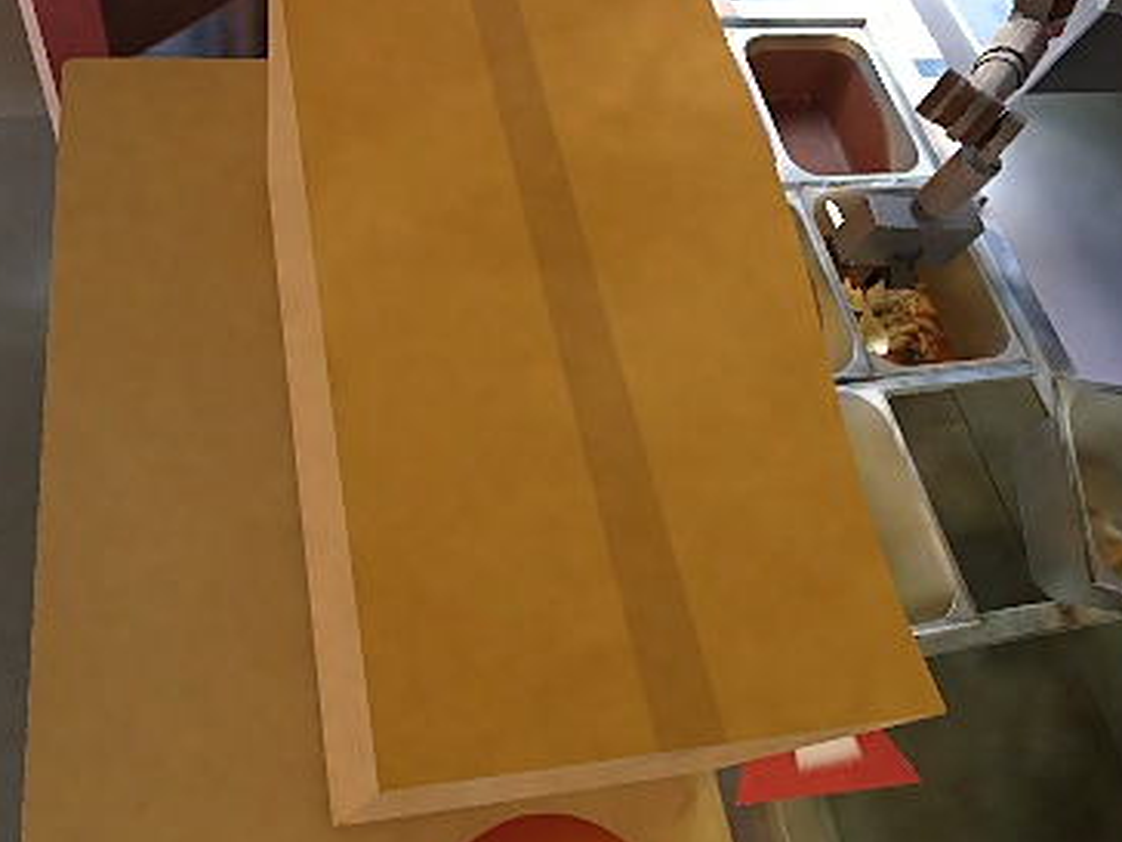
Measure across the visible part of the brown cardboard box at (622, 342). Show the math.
Real size: about 50.5 cm
Endpoints: (287, 376), (819, 323)
Size in pixels = sqrt((819 - 287)^2 + (376 - 323)^2) = 535 px
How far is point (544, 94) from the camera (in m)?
0.93
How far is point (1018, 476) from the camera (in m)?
1.28
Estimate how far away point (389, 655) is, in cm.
64.6
